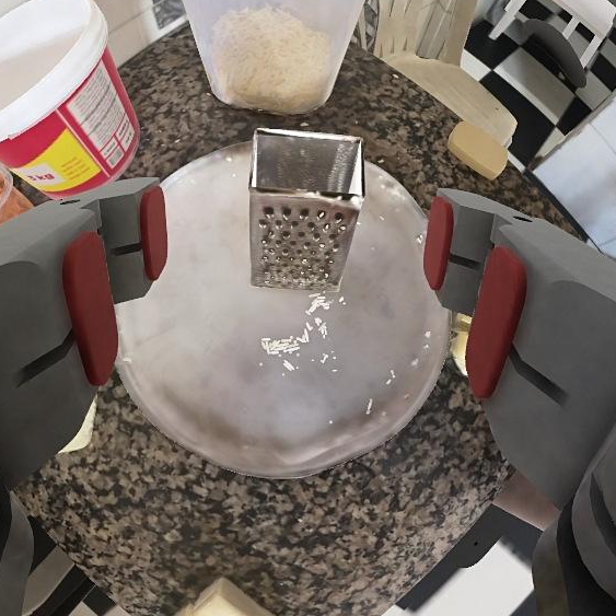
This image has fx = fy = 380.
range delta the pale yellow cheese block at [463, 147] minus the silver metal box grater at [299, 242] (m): 0.136
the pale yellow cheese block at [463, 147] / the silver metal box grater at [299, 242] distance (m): 0.279
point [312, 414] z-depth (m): 0.353
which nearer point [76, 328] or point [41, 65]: point [76, 328]
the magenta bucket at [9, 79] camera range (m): 0.282
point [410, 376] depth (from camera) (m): 0.364
